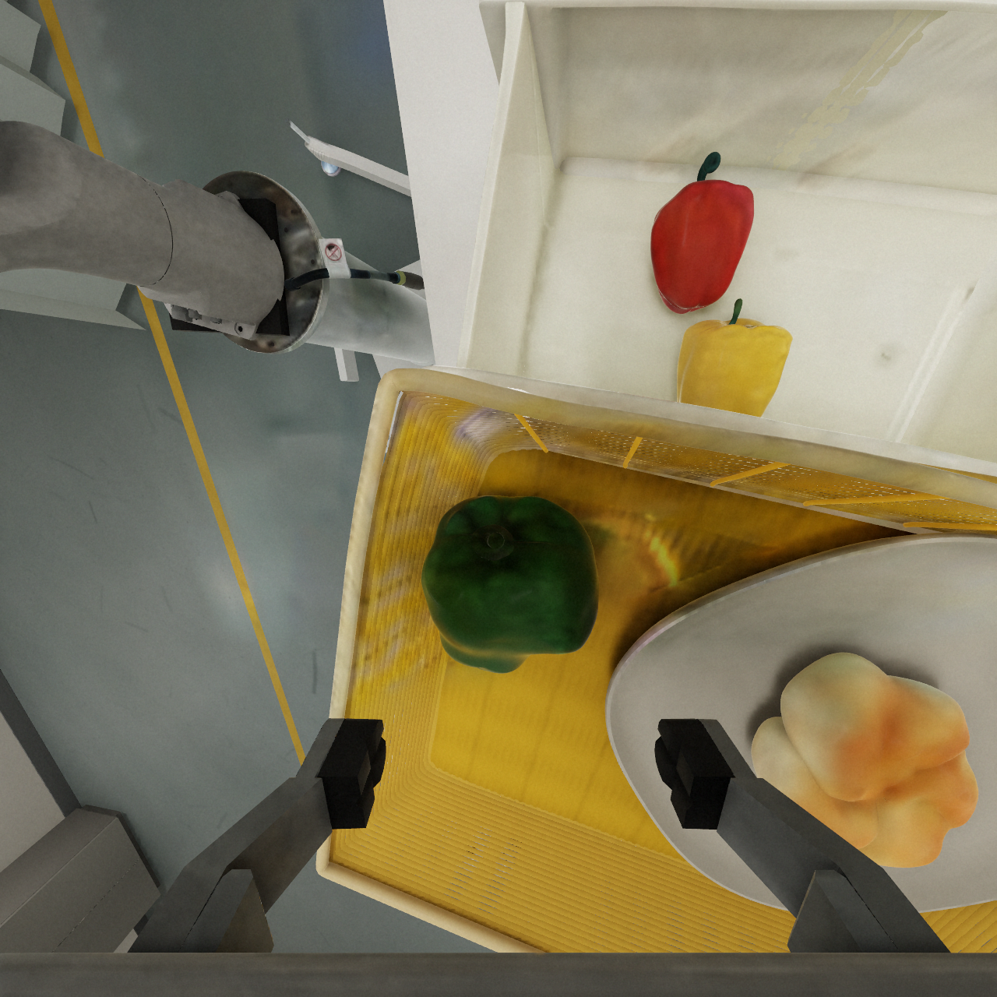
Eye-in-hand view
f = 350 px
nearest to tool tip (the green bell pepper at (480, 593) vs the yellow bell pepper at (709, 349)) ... green bell pepper
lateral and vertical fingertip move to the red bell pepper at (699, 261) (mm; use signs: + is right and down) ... +138, -184
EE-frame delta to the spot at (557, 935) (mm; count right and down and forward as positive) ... +31, +236, +55
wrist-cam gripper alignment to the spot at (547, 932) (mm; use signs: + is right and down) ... +25, +235
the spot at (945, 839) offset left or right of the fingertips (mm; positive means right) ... +235
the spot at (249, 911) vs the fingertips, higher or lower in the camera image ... lower
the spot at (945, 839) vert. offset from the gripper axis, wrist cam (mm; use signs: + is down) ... +137
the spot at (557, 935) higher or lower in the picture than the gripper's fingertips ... lower
